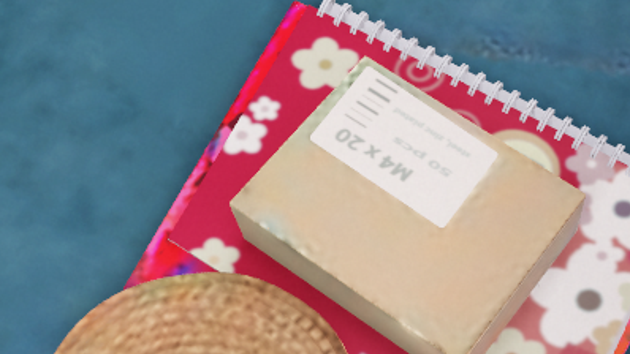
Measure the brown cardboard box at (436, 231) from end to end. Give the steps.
True size ≈ 12.1 cm
Edges: (294, 132), (528, 295)
Size in pixels = √((528 − 294)² + (295 − 132)²) = 285 px
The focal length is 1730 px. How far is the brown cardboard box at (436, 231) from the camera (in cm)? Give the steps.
Distance from the camera = focal length × true size / size in pixels = 1730 × 12.1 / 285 = 73.4 cm
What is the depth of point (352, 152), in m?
0.73
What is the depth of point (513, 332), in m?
0.76
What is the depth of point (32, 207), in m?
0.81
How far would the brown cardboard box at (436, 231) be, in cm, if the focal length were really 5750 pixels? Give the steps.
Distance from the camera = focal length × true size / size in pixels = 5750 × 12.1 / 285 = 244.1 cm
